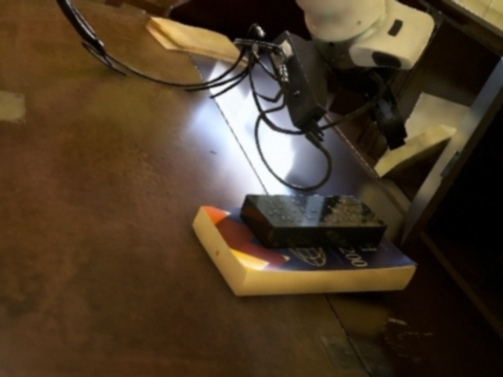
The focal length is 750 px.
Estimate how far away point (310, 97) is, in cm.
82.7
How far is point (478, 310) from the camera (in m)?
0.805
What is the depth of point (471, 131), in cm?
80.9
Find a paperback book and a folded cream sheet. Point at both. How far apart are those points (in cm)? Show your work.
Paperback book: at (252, 262), depth ~ 64.1 cm
Folded cream sheet: at (200, 43), depth ~ 124.4 cm
Gap across the image ~ 31.1 cm
Depth gap = 124.4 - 64.1 = 60.3 cm
Total distance = sqrt(gap across the image**2 + depth gap**2) = sqrt(31.1**2 + 60.3**2) = 67.8 cm
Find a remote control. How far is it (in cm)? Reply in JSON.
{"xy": [278, 215], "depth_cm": 67.7}
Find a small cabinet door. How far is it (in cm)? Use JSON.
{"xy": [495, 100], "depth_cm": 77.4}
